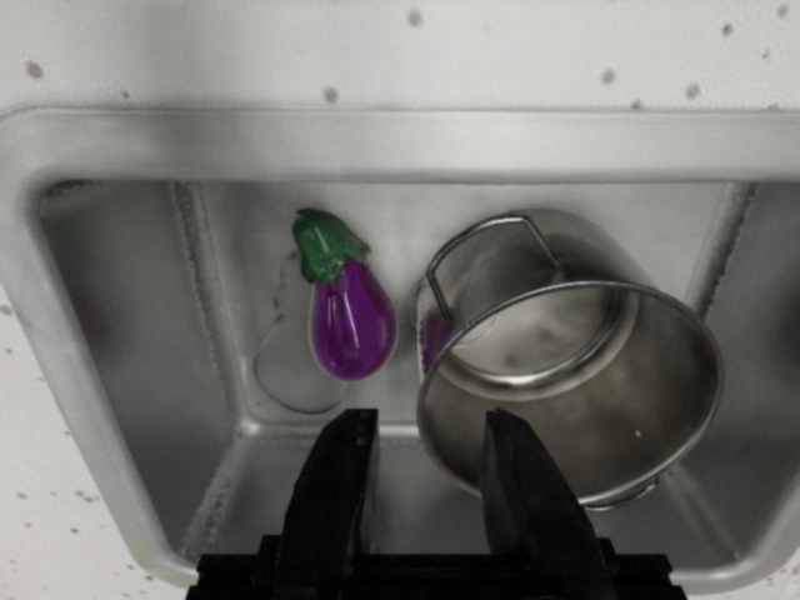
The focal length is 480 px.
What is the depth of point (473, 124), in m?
0.104
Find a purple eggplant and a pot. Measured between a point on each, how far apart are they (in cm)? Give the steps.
Purple eggplant: pixel (341, 298), depth ≈ 18.7 cm
Pot: pixel (556, 296), depth ≈ 20.5 cm
Offset across the image ≈ 8.9 cm
Depth offset = 20.5 - 18.7 = 1.8 cm
Total distance = sqrt(offset across the image^2 + depth offset^2) = sqrt(8.9^2 + 1.8^2) = 9.1 cm
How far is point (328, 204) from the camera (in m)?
0.186
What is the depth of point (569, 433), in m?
0.199
